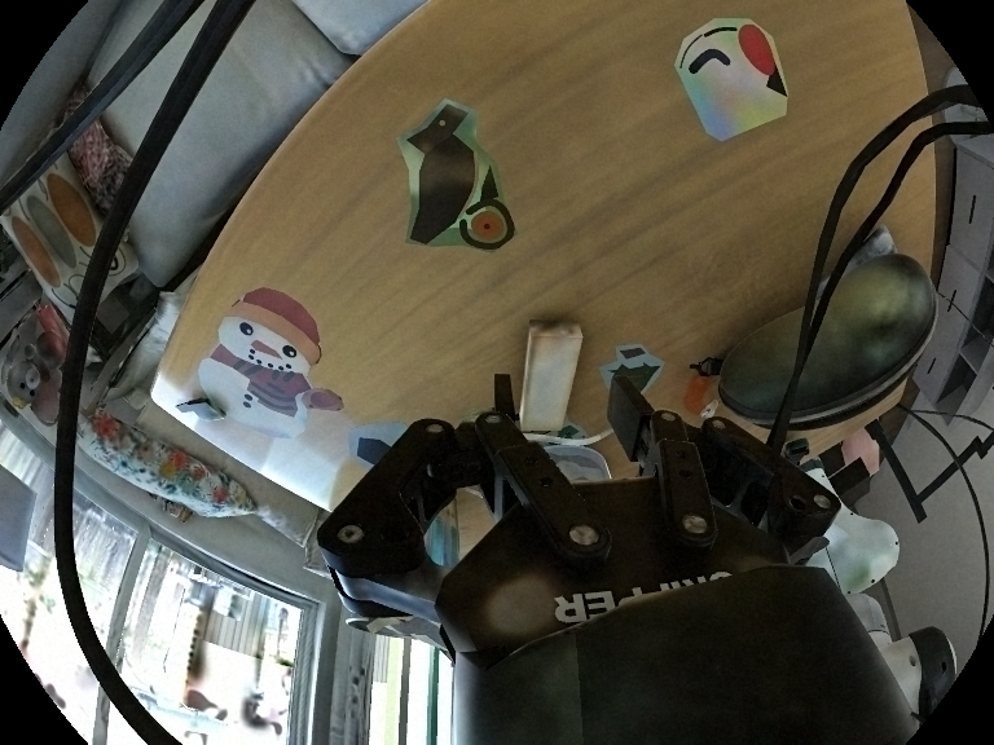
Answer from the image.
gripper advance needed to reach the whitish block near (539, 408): 4 centimetres
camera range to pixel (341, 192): 15 centimetres
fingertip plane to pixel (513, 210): 2 centimetres
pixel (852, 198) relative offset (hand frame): 18 centimetres right, 11 centimetres up, 1 centimetre forward
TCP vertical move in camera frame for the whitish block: down
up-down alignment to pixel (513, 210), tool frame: 8 centimetres up
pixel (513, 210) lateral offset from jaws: 2 centimetres left
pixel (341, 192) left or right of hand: left
